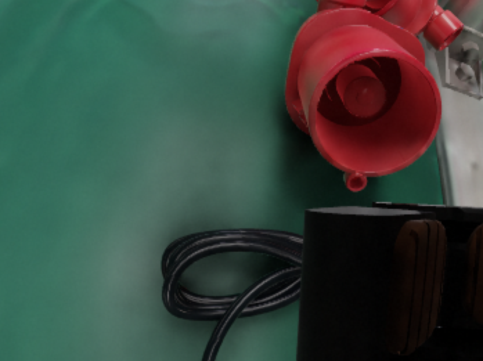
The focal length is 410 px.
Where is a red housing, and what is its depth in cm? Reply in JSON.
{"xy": [397, 107], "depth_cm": 15.9}
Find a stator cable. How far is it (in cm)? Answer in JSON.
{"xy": [216, 242], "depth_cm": 12.7}
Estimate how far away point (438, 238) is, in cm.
5.3
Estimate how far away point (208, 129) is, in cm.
16.3
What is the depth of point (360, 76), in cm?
13.8
